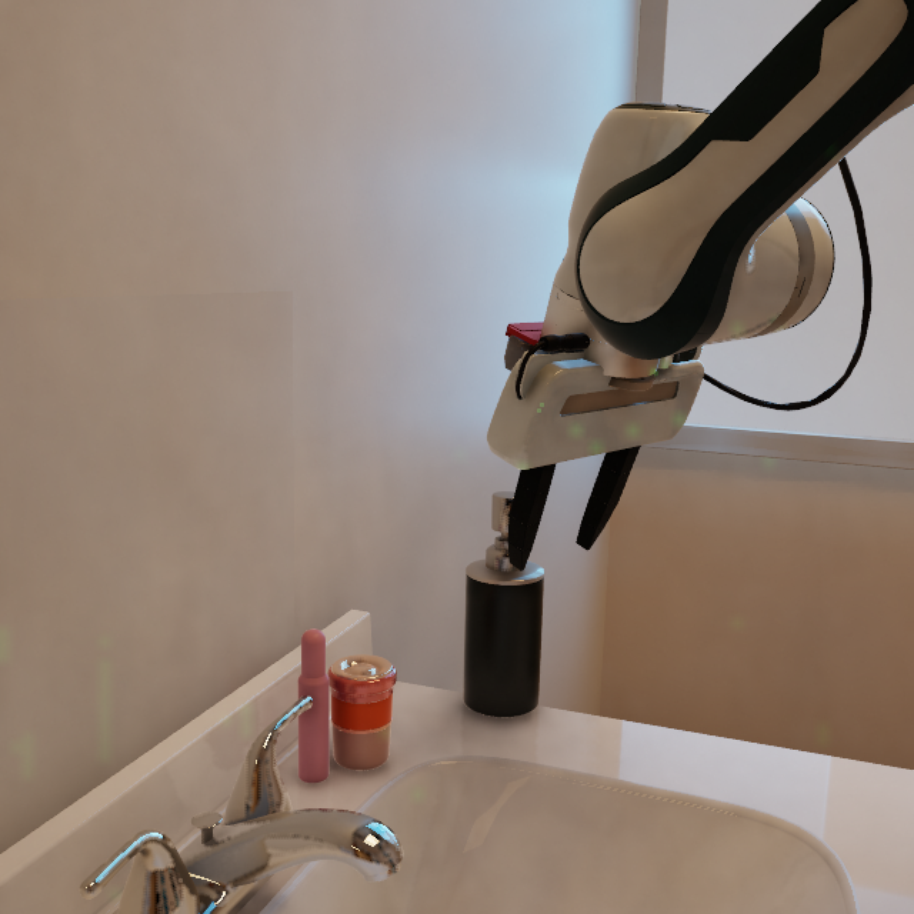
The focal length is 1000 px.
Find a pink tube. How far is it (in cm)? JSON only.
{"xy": [310, 773], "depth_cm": 70.4}
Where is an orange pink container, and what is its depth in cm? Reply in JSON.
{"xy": [369, 723], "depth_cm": 71.5}
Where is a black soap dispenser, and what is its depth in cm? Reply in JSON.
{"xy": [489, 624], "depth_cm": 80.3}
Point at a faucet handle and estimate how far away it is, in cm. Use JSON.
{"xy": [152, 849], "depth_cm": 51.4}
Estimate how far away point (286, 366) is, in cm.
76.3
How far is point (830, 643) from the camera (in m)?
1.950
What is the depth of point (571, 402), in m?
0.681
